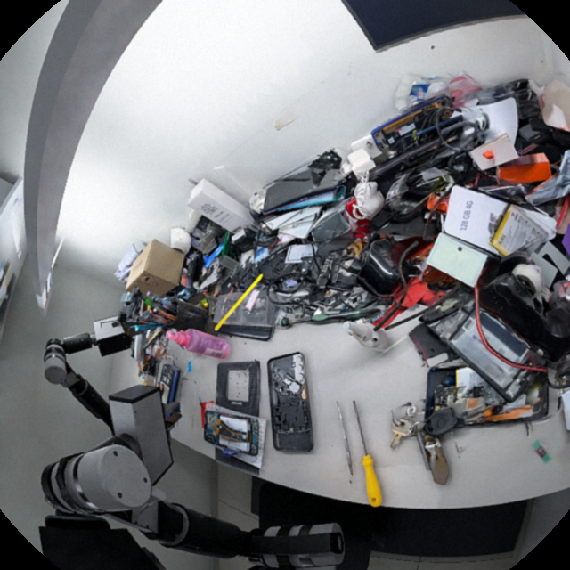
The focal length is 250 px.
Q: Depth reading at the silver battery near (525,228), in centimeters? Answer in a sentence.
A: Measured from the camera, the silver battery near (525,228) is 20.5 cm away.
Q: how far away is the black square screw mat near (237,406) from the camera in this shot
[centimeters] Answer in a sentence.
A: The depth of the black square screw mat near (237,406) is 45.7 cm.
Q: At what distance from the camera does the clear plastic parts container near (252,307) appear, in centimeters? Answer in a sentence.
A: The z-distance from the camera to the clear plastic parts container near (252,307) is 48.1 cm.
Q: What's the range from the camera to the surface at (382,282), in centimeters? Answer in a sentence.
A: Looking through the camera, the surface at (382,282) is about 33.2 cm away.
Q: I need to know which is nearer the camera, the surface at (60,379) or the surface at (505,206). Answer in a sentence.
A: Of the surface at (505,206) and the surface at (60,379), the one nearer the lens is the surface at (505,206).
